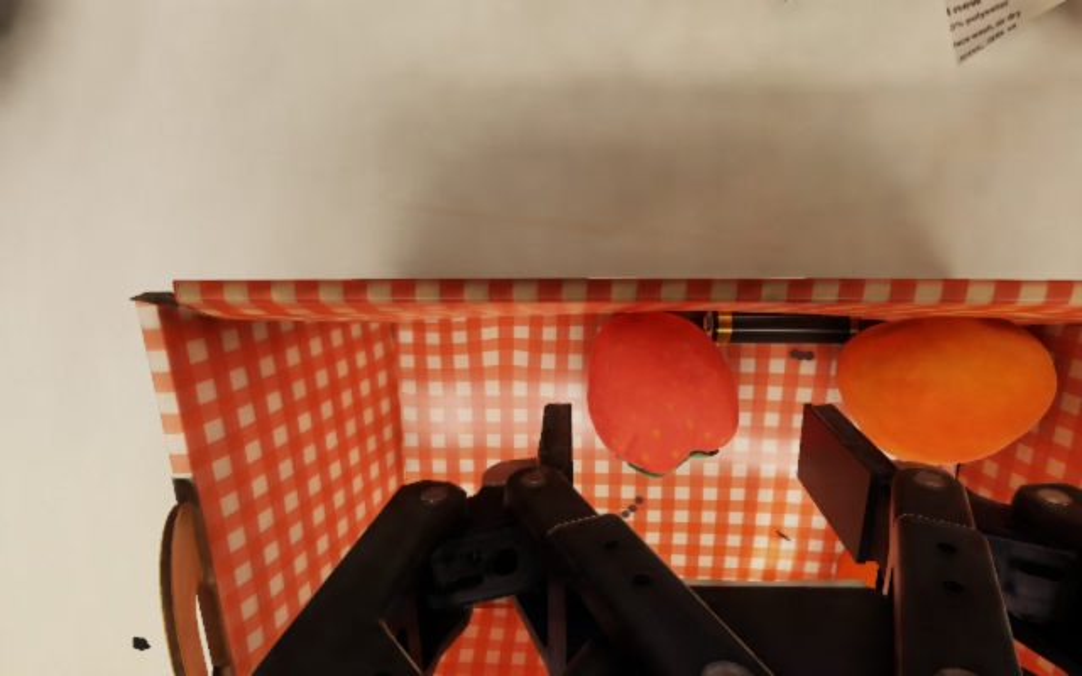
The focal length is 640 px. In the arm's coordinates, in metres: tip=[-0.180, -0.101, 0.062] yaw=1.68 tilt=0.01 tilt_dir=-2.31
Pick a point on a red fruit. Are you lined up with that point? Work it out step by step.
Red fruit: at (687, 404)
Going straight down, the gripper lands at: (669, 398)
Gap right in the picture ≈ 0.006 m
Gap up in the picture ≈ -0.002 m
Picture right, in the arm's axes = (cos(yaw), sin(yaw)) = (cos(1.68), sin(1.68)) = (-0.109, 0.994)
Picture up, in the arm's axes = (-sin(yaw), cos(yaw)) = (-0.994, -0.109)
Move = gap right × picture right + gap up × picture up = 0.006 × (-0.109, 0.994) + (-0.002) × (-0.994, -0.109) = (0.001, 0.006) m
Target = tip + move = (-0.180, -0.101) + (0.001, 0.006) = (-0.179, -0.095) m
Distance to move = √(0.001² + 0.006²) = 0.006 m
Lined up (within 0.02 m)? 0.006 < 0.02, so yes
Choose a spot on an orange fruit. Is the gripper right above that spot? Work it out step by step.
Orange fruit: at (984, 382)
Going straight down, the gripper lands at: (669, 398)
Gap right in the picture ≈ 0.084 m
Gap up in the picture ≈ 0.009 m
Picture right, in the arm's axes = (cos(yaw), sin(yaw)) = (cos(1.68), sin(1.68)) = (-0.109, 0.994)
Picture up, in the arm's axes = (-sin(yaw), cos(yaw)) = (-0.994, -0.109)
Move = gap right × picture right + gap up × picture up = 0.084 × (-0.109, 0.994) + 0.009 × (-0.994, -0.109) = (-0.018, 0.083) m
Target = tip + move = (-0.180, -0.101) + (-0.018, 0.083) = (-0.198, -0.018) m
Distance to move = √((-0.018)² + 0.083²) = 0.085 m
Lined up (within 0.02 m)? 0.085 ≥ 0.02, so no
